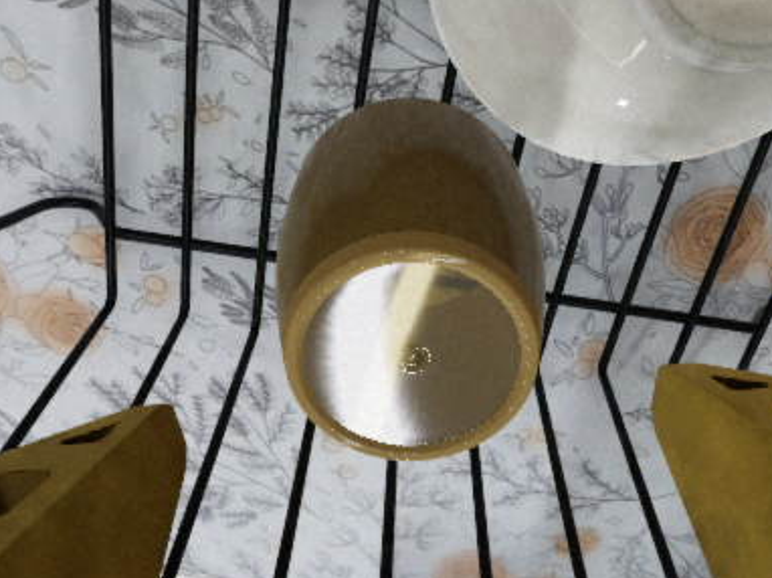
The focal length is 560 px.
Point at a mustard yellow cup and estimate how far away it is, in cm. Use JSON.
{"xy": [389, 241], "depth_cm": 9.7}
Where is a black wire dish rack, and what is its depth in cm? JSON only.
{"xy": [106, 53], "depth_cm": 16.1}
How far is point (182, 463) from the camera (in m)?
0.096
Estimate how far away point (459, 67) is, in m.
0.146
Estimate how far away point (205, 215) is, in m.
0.206
